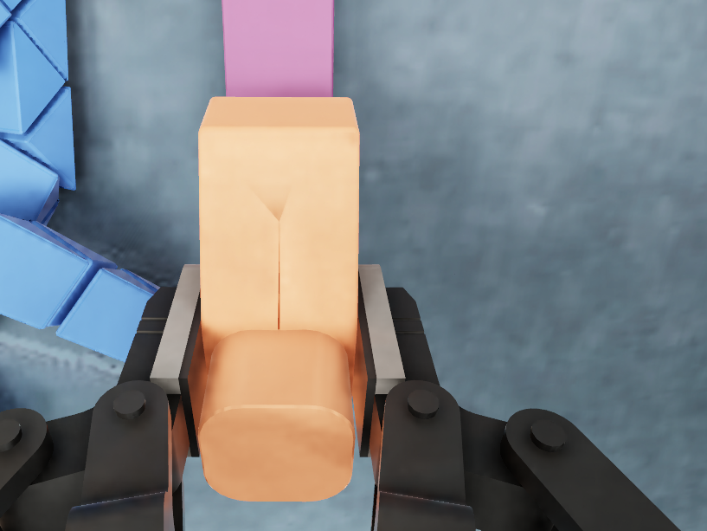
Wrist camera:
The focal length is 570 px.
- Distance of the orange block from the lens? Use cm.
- ~11.0 centimetres
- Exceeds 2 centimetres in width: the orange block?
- yes
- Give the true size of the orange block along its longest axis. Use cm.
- ~8.0 centimetres
